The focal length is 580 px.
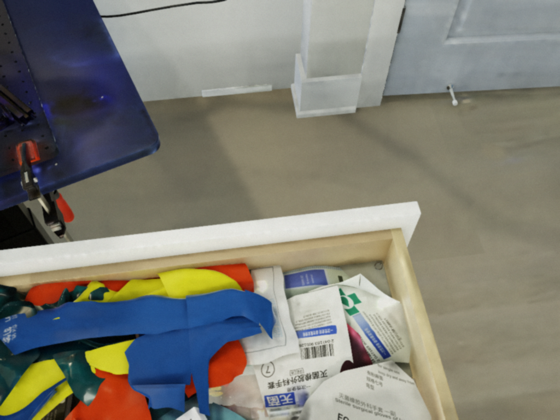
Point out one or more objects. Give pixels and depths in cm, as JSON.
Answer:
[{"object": "white drawer", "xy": [281, 239], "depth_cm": 73.2}, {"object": "blue plastic material", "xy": [199, 316], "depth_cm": 68.2}]

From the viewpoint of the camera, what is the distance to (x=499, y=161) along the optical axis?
1823 mm

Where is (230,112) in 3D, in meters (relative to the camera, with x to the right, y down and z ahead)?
(-0.163, -0.322, 1.909)

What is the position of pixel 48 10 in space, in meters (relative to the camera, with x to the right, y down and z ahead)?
(-0.422, -0.364, 1.057)

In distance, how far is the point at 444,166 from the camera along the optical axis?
1.81 meters

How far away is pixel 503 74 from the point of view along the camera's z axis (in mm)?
1866

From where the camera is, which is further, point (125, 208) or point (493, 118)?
point (493, 118)

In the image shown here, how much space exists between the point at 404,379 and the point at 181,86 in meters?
1.44

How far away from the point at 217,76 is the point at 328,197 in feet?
1.78

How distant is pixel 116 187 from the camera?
174.7 cm

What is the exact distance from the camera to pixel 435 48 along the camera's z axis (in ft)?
5.72

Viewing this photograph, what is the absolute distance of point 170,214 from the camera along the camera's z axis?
1.70 m

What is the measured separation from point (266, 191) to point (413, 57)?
23.92 inches

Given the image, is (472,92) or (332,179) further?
(472,92)

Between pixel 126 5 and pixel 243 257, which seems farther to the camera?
pixel 126 5

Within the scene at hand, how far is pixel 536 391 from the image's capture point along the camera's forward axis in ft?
4.75

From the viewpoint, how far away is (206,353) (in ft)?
2.17

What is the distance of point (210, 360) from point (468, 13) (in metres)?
1.36
